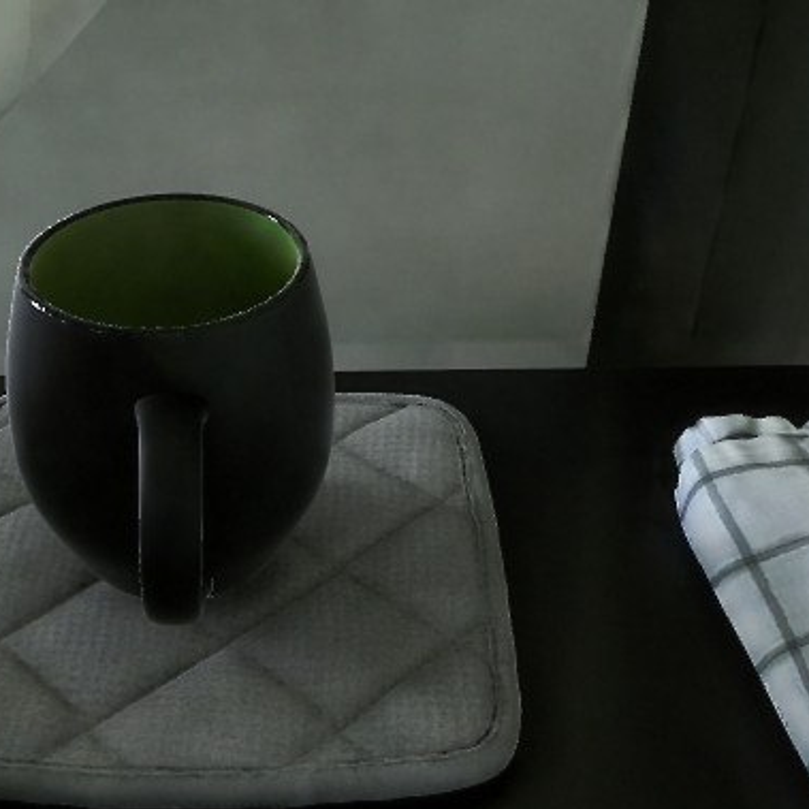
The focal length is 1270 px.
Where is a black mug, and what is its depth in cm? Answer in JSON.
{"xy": [107, 357], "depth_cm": 34.9}
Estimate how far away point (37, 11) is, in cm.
6.0
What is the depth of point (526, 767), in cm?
37.8
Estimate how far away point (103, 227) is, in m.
0.408
